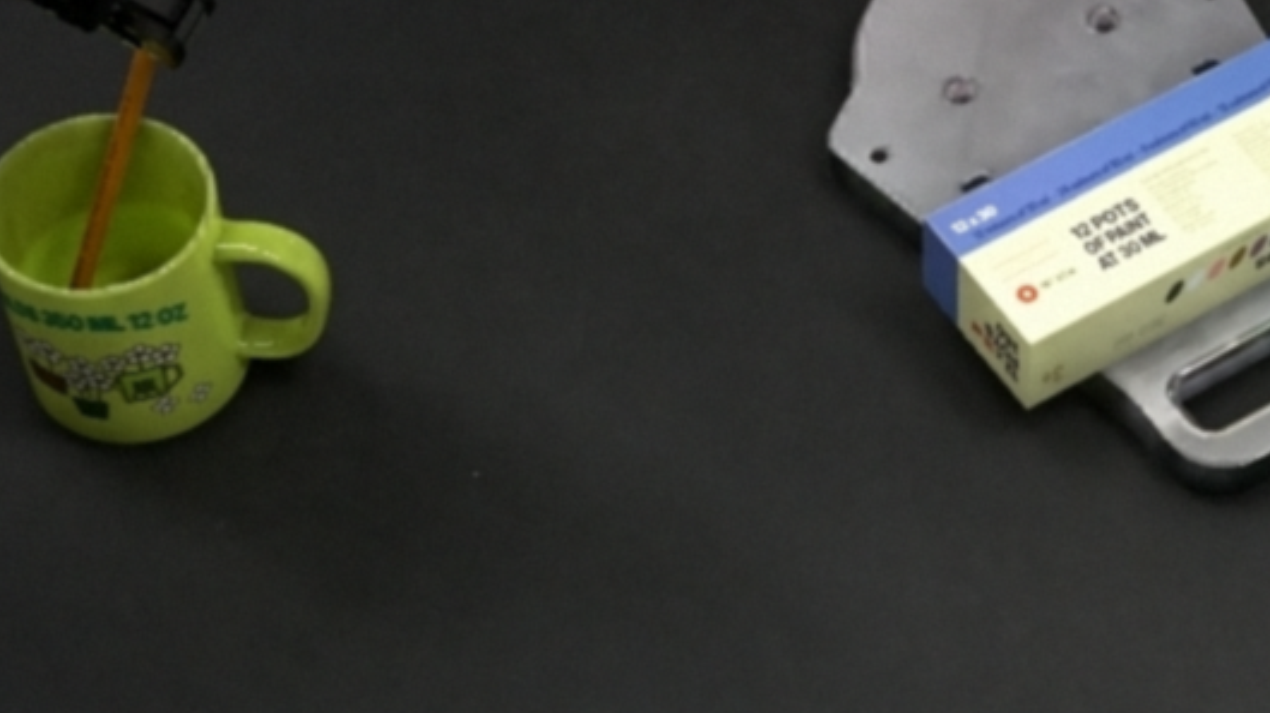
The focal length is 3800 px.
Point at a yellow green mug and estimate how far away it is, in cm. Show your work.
Pixel: (133, 334)
Endpoints: (41, 129), (230, 398)
Span in the image = √((230 - 41)² + (398 - 129)²) = 329 px
True span ≈ 12.2 cm
Depth = focal length × true span / span in the image = 3800 × 12.2 / 329 = 140.9 cm
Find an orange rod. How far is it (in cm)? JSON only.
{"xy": [94, 246], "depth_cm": 141.8}
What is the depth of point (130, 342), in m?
1.388
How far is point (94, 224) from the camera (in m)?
1.415
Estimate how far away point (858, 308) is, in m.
1.494
